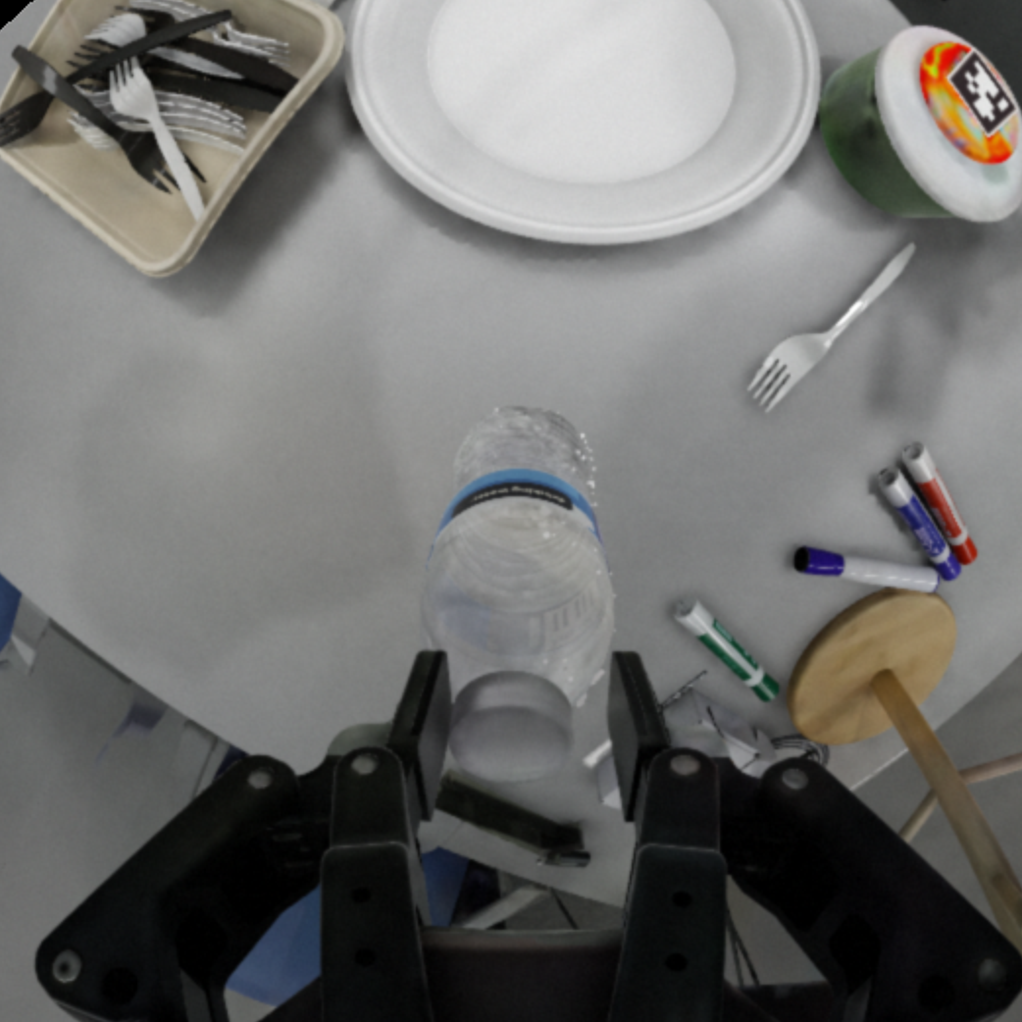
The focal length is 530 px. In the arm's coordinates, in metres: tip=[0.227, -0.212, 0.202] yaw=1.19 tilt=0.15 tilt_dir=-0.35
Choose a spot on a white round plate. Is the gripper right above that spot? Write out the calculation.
White round plate: at (469, 42)
Going straight down, the gripper lands at: (530, 454)
Gap right in the picture ≈ -0.030 m
Gap up in the picture ≈ 0.227 m
Picture right, in the arm's axes = (cos(yaw), sin(yaw)) = (cos(1.19), sin(1.19)) = (0.372, 0.928)
Picture up, in the arm's axes = (-sin(yaw), cos(yaw)) = (-0.928, 0.372)
Move = gap right · picture right + gap up · picture up = -0.030 · (0.372, 0.928) + 0.227 · (-0.928, 0.372) = (-0.222, 0.057) m
Target = tip + move = (0.227, -0.212) + (-0.222, 0.057) = (0.005, -0.155) m
Distance to move = √((-0.222)² + 0.057²) = 0.229 m
Lined up (within 0.02 m)? 0.229 ≥ 0.02, so no
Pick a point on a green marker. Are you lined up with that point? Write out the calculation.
Green marker: at (689, 616)
Going straight down, the gripper lands at: (530, 454)
Gap right in the picture ≈ 0.099 m
Gap up in the picture ≈ -0.100 m
Picture right, in the arm's axes = (cos(yaw), sin(yaw)) = (cos(1.19), sin(1.19)) = (0.372, 0.928)
Picture up, in the arm's axes = (-sin(yaw), cos(yaw)) = (-0.928, 0.372)
Move = gap right · picture right + gap up · picture up = 0.099 · (0.372, 0.928) + (-0.100) · (-0.928, 0.372) = (0.130, 0.055) m
Target = tip + move = (0.227, -0.212) + (0.130, 0.055) = (0.357, -0.157) m
Distance to move = √(0.130² + 0.055²) = 0.141 m
Lined up (within 0.02 m)? 0.141 ≥ 0.02, so no
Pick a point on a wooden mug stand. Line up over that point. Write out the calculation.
Wooden mug stand: at (917, 646)
Going straight down, the gripper lands at: (530, 454)
Gap right in the picture ≈ 0.309 m
Gap up in the picture ≈ -0.138 m
Picture right, in the arm's axes = (cos(yaw), sin(yaw)) = (cos(1.19), sin(1.19)) = (0.372, 0.928)
Picture up, in the arm's axes = (-sin(yaw), cos(yaw)) = (-0.928, 0.372)
Move = gap right · picture right + gap up · picture up = 0.309 · (0.372, 0.928) + (-0.138) · (-0.928, 0.372) = (0.243, 0.235) m
Target = tip + move = (0.227, -0.212) + (0.243, 0.235) = (0.470, 0.023) m
Distance to move = √(0.243² + 0.235²) = 0.338 m
Lined up to begin with (within 0.02 m)? 0.338 ≥ 0.02, so no
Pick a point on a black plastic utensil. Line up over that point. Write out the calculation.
Black plastic utensil: at (201, 87)
Going straight down, the gripper lands at: (530, 454)
Gap right in the picture ≈ -0.173 m
Gap up in the picture ≈ 0.229 m
Picture right, in the arm's axes = (cos(yaw), sin(yaw)) = (cos(1.19), sin(1.19)) = (0.372, 0.928)
Picture up, in the arm's axes = (-sin(yaw), cos(yaw)) = (-0.928, 0.372)
Move = gap right · picture right + gap up · picture up = -0.173 · (0.372, 0.928) + 0.229 · (-0.928, 0.372) = (-0.277, -0.075) m
Target = tip + move = (0.227, -0.212) + (-0.277, -0.075) = (-0.050, -0.287) m
Distance to move = √((-0.277)² + (-0.075)²) = 0.287 m
Lined up to begin with (within 0.02 m)? 0.287 ≥ 0.02, so no
